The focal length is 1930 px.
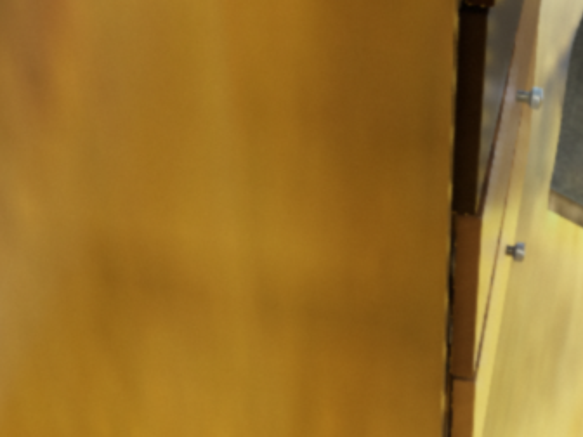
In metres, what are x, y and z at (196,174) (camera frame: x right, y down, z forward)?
(-0.057, -0.027, 1.157)

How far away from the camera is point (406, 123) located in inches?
42.44

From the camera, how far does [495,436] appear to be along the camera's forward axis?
157.0cm

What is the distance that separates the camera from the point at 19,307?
1.318 m

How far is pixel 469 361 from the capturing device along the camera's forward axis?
50.10 inches

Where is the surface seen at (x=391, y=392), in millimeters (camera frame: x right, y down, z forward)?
(66, 116, 1296)

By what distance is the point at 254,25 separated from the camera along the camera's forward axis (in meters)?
1.042

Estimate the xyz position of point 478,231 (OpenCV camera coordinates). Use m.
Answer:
(0.112, 0.008, 1.162)

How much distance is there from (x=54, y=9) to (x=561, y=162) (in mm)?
737

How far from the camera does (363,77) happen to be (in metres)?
1.055

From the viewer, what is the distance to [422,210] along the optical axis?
1.136m

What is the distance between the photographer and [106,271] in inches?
49.59

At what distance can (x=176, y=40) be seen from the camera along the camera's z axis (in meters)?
1.066
